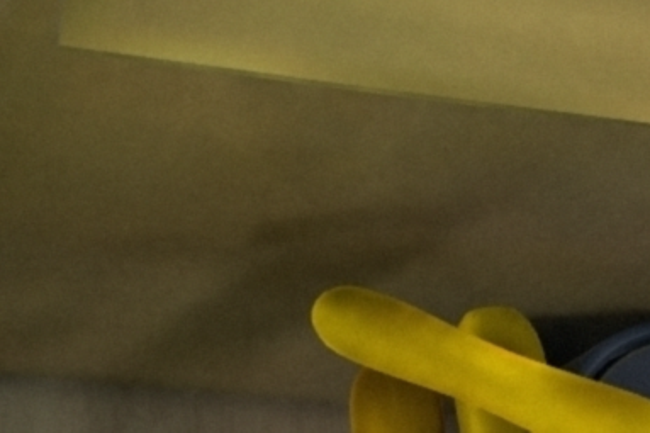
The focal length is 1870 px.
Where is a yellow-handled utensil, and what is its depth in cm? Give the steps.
Position in the image: (552, 394)
Endpoints: (489, 412), (513, 353)
Size in pixels = √((513 - 489)² + (412 - 353)²) = 64 px
Physical size ≈ 1.7 cm
Distance = focal length × physical size / size in pixels = 1870 × 1.7 / 64 = 49.7 cm
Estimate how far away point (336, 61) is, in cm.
38.2
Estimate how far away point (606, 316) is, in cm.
65.6
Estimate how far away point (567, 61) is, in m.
0.412
